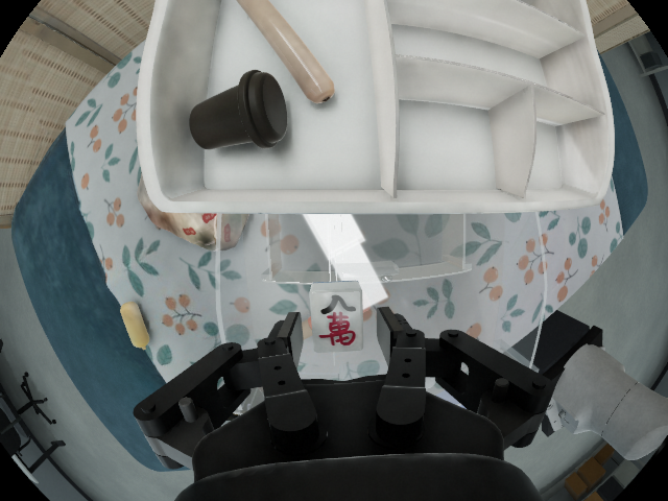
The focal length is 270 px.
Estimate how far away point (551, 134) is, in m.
0.102
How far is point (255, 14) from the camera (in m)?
0.083
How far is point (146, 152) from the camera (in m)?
0.072
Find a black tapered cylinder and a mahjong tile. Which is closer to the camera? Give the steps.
Black tapered cylinder: pixel (217, 117), depth ≈ 7.9 cm
Mahjong tile: pixel (328, 301), depth ≈ 15.7 cm
Comparison: 7.9 < 15.7
Closer to the camera: black tapered cylinder
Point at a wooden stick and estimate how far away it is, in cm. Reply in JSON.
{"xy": [263, 9], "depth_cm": 8.1}
